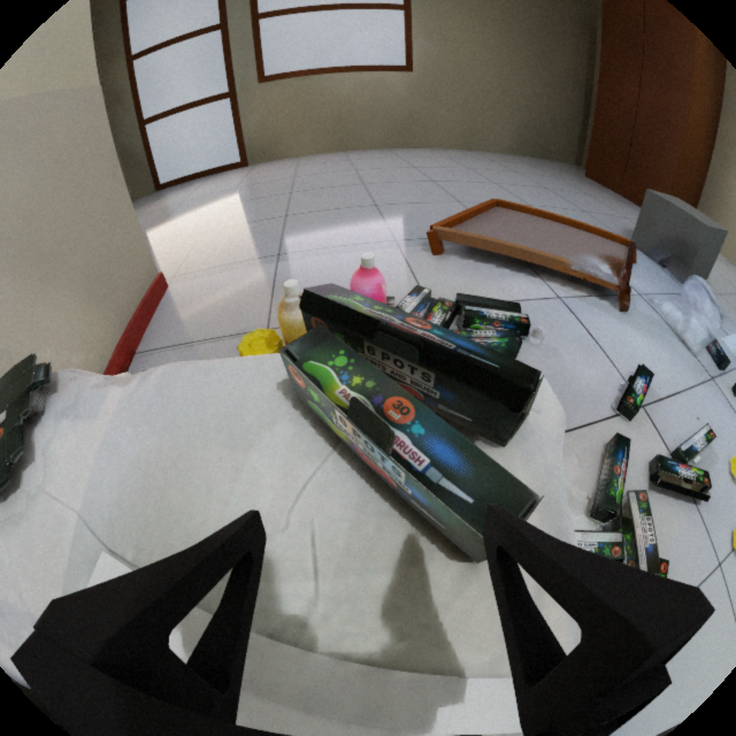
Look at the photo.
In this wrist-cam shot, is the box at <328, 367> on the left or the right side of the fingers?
Left.

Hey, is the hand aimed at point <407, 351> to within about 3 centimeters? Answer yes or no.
No.

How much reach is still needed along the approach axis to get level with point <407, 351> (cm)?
9.5 centimeters.

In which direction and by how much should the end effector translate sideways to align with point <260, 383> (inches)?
3.2 inches to the left.

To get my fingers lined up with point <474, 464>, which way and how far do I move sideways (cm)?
4.6 centimeters to the right.

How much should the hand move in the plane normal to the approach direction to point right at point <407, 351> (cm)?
2.0 centimeters to the right, 3.5 centimeters up.

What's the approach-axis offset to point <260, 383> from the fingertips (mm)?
137 millimeters.

